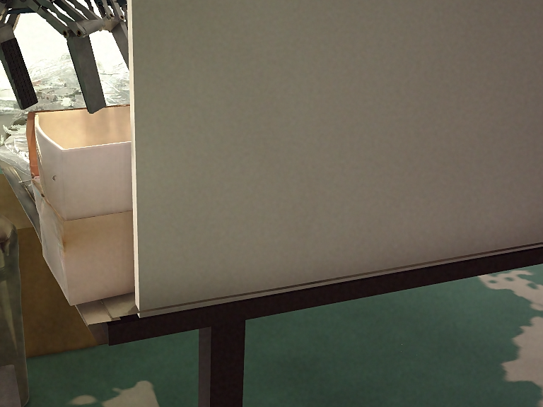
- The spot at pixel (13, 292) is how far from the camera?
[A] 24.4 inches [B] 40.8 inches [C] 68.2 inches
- [C] 68.2 inches
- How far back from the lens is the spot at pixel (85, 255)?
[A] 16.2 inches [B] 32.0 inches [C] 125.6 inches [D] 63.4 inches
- [B] 32.0 inches
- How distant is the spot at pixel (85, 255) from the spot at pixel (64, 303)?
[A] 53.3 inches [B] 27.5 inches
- [A] 53.3 inches
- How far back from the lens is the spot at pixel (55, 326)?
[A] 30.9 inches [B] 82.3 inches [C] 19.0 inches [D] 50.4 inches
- [B] 82.3 inches
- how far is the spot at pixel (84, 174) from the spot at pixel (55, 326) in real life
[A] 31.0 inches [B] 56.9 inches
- [B] 56.9 inches
